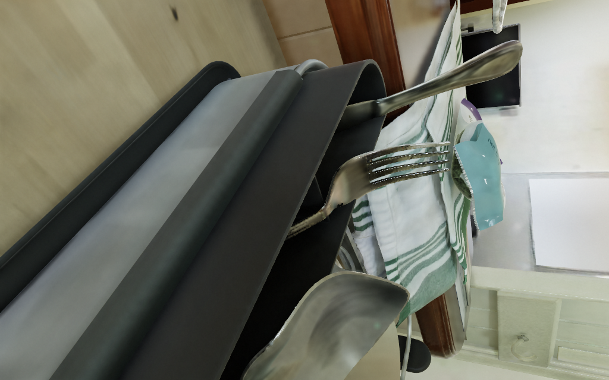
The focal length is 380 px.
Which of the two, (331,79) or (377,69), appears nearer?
(331,79)

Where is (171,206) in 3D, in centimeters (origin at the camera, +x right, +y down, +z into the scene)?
(-5.7, 0.7, 16.1)

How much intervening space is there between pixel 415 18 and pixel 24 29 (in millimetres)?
267

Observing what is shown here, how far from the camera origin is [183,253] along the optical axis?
0.440 feet

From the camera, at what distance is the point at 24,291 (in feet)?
0.50

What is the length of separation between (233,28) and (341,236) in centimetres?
25.2

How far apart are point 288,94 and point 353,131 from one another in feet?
0.21

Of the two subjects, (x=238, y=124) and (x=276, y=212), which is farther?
(x=238, y=124)

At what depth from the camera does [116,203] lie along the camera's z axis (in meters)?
0.18

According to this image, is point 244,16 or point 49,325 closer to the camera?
point 49,325

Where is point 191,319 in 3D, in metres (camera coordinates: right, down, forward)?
(-0.035, 0.040, 0.117)

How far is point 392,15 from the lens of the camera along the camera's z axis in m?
0.25

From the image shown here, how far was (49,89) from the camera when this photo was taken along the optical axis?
21.1 cm

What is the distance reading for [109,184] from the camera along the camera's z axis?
0.19 m

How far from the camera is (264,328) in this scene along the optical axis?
0.532ft

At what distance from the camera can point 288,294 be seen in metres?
0.17

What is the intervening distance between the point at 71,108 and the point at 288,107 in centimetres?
13.0
